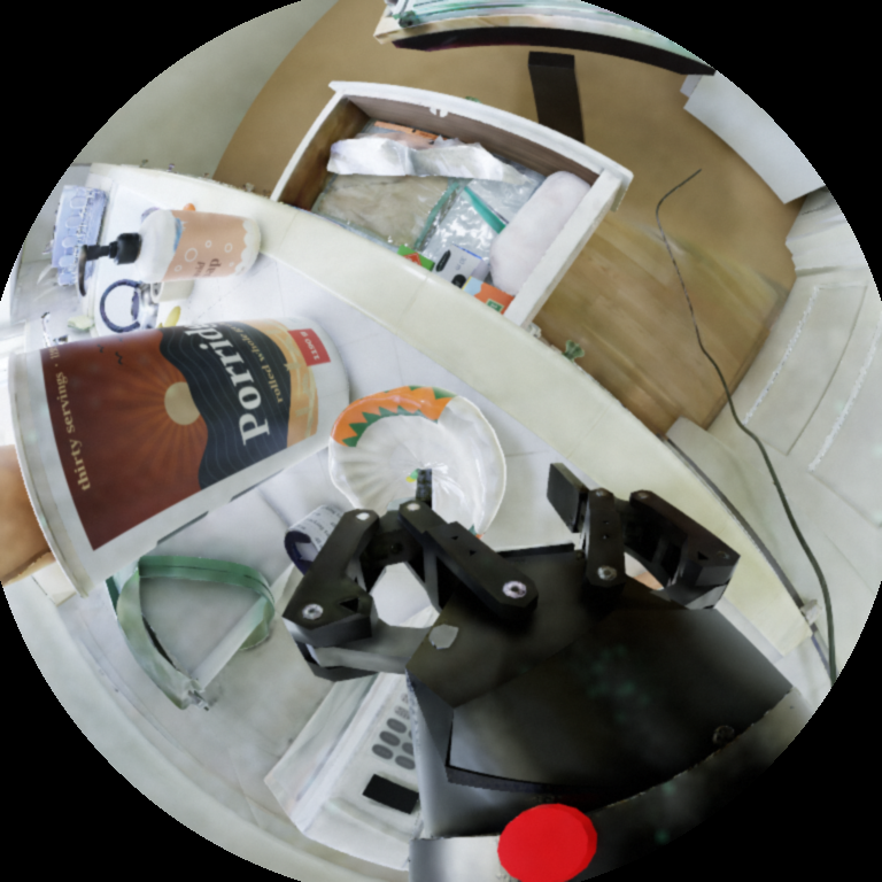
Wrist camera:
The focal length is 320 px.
- point (332,322) left or right of hand: Left
- closest to claw, the open drawer at (496,130) or the orange label soap bottle at (182,244): The orange label soap bottle
- offset to point (159,226), gripper frame: Left: 24 cm, then up: 19 cm, then forward: 3 cm
- three-part TCP move to point (492,528): Right: 2 cm, then down: 7 cm, then forward: 6 cm
- wrist-cam vertical offset from the gripper's centerline to point (332,322): Up: 9 cm
- point (332,322) range from camera: 25 cm
